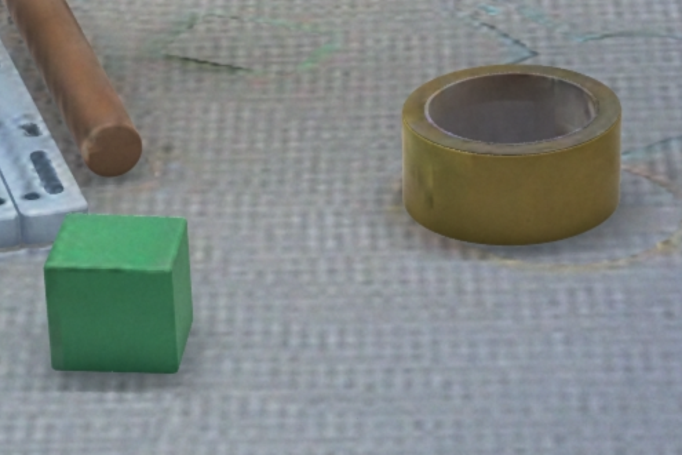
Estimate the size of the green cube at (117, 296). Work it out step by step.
Physical size ≈ 6.9 cm
Edges: (117, 215), (117, 371)
Size in the image = 371 - 215 = 156 px
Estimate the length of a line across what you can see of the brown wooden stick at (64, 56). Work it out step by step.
Physical size ≈ 2.8 cm
Edges: (38, 70), (89, 44)
Size in the image = √((89 - 38)² + (70 - 44)²) = 57 px
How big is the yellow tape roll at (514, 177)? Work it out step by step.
Physical size ≈ 9.9 cm
Edges: (402, 154), (621, 154)
Size in the image = 621 - 402 = 219 px
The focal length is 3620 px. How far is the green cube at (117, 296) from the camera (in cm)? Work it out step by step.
Depth = focal length × physical size / size in the image = 3620 × 6.9 / 156 = 160.1 cm
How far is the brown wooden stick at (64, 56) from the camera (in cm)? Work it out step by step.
Depth = focal length × physical size / size in the image = 3620 × 2.8 / 57 = 177.8 cm
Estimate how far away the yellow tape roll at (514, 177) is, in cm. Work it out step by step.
Depth = focal length × physical size / size in the image = 3620 × 9.9 / 219 = 163.6 cm
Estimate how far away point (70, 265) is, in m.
1.513
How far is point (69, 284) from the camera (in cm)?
151.4
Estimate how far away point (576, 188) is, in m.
1.612
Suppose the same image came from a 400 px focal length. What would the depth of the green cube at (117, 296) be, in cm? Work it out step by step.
Depth = focal length × physical size / size in the image = 400 × 6.9 / 156 = 17.7 cm
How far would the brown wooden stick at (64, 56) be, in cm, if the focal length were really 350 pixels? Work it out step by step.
Depth = focal length × physical size / size in the image = 350 × 2.8 / 57 = 17.2 cm
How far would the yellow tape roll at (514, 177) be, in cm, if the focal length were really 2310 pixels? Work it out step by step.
Depth = focal length × physical size / size in the image = 2310 × 9.9 / 219 = 104.4 cm
